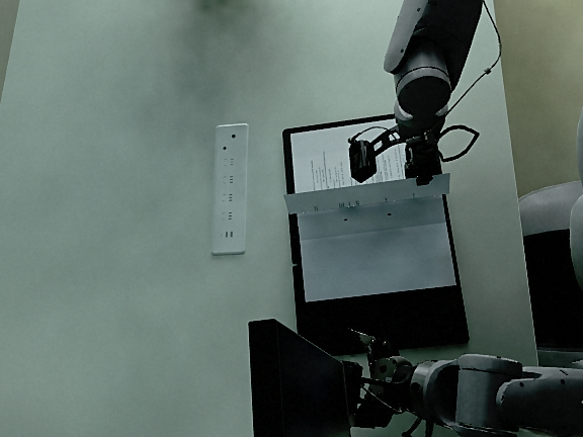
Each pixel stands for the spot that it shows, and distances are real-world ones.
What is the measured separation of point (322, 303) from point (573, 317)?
2.537 feet

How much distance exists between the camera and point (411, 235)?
1.193 meters

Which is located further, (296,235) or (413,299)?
(296,235)

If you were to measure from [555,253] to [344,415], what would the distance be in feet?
3.885

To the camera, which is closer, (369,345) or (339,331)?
(369,345)

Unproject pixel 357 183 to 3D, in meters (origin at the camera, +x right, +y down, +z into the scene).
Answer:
(0.138, -0.073, 1.241)

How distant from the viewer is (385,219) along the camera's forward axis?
1207 mm

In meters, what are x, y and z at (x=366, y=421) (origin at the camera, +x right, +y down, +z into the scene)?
(0.109, 0.291, 0.857)

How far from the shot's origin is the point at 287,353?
0.430m

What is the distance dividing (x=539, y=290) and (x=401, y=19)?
1.028 meters

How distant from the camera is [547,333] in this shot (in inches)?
61.68

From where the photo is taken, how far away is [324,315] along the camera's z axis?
118.0 cm

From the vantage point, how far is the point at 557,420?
70.4cm

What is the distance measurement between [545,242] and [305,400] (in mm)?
1262

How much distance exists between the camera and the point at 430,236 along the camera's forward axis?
3.889 ft

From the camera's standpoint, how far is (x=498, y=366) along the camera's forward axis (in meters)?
0.713

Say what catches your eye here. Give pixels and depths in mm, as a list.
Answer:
- white power strip [236, 149]: 1324 mm

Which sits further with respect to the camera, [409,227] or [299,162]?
[299,162]
